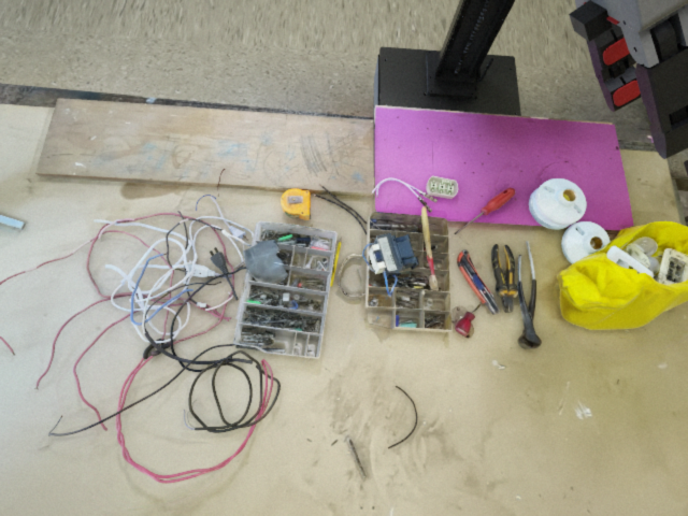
**Could you tell me how far apart the yellow plastic bag seen at (588, 282) and the wooden plank seen at (187, 157) really are? (in meters) Digits only.**
0.913

**how far is the tape measure seen at (291, 206) from the parts tray seen at (281, 305) in real life
(in meters) Digits only.**
0.224

**does the camera sit more than 2 m from point (638, 344)
(Y/N)**
N

**Depth of the pink board seen at (413, 146) from the viewer? (in meters) Digits only.**
0.945

**Say the depth of point (101, 203). (in meters) Digits only.**
0.878

**Which is the closer of the two, the yellow plastic bag seen at (588, 282) or the wooden plank seen at (187, 157)?**
yellow plastic bag

